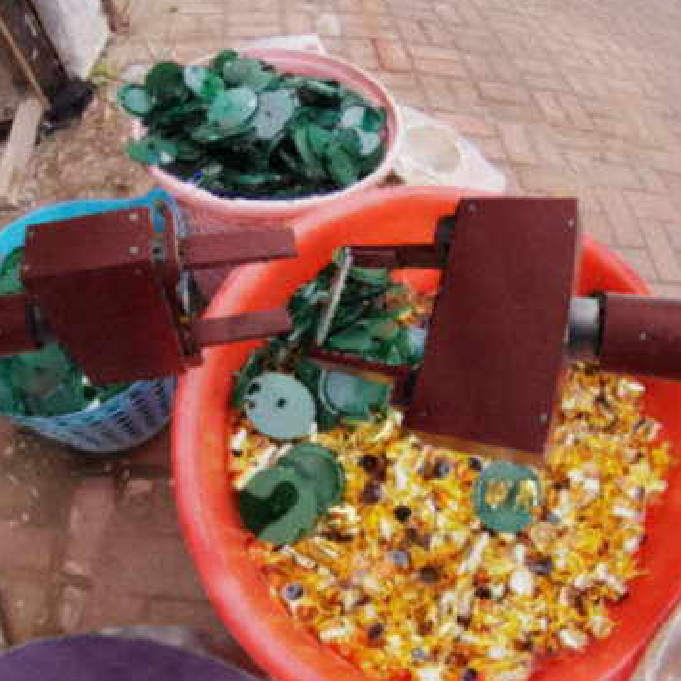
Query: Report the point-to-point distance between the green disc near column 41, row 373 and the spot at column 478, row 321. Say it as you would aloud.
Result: five hundred forty-six millimetres
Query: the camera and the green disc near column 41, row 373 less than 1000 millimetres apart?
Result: yes
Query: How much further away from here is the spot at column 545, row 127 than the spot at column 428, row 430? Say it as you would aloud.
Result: one thousand one hundred seventy-one millimetres
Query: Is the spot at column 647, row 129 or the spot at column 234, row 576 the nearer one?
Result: the spot at column 234, row 576
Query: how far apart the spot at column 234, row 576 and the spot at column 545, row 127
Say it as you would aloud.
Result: one thousand five hundred thirty-five millimetres
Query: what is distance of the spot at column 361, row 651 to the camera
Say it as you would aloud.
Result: four hundred thirty-nine millimetres
